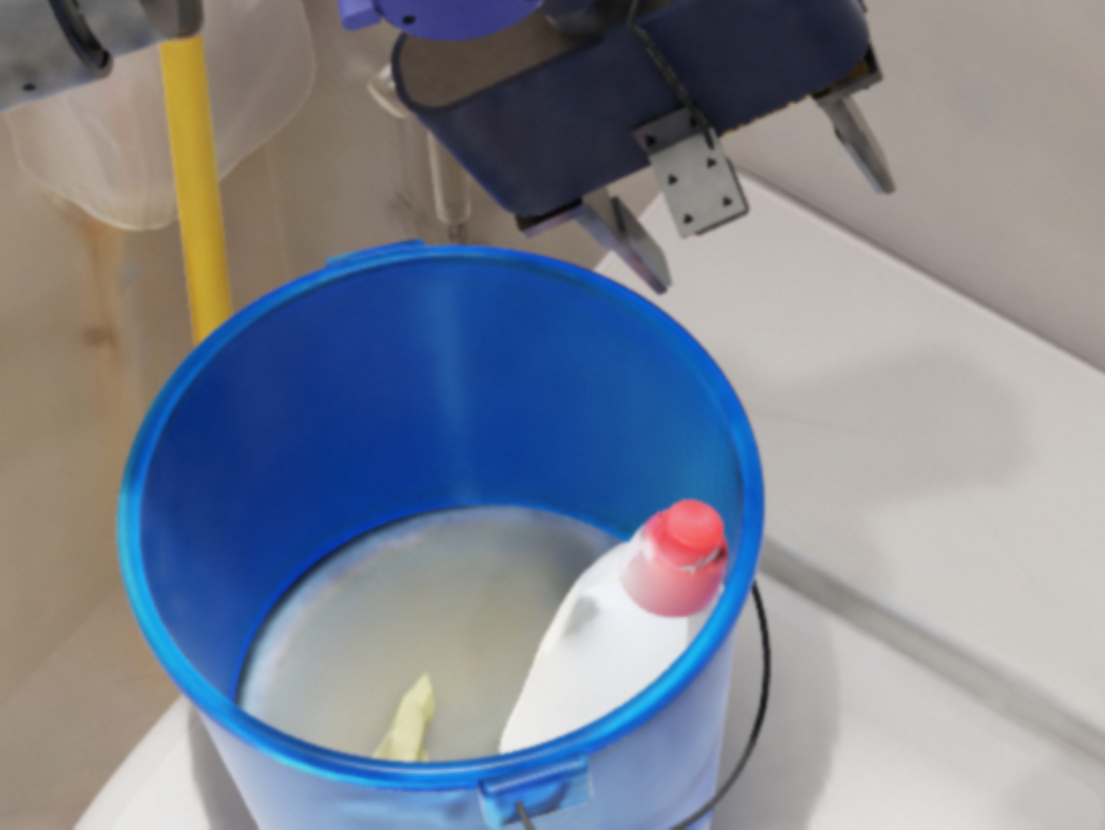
I want to know how far the red bottle cap at <694, 524> is from the camera. I need it in centimetres. Roughly is fine.
=> 155 cm.
Judging by the image, how wide do you think the red bottle cap at <694, 524> is (centimetres)? Roughly is fine.
=> 4 cm.
From the camera, how far is the yellow pole (centimetres)? Roughly is fine.
=> 192 cm.
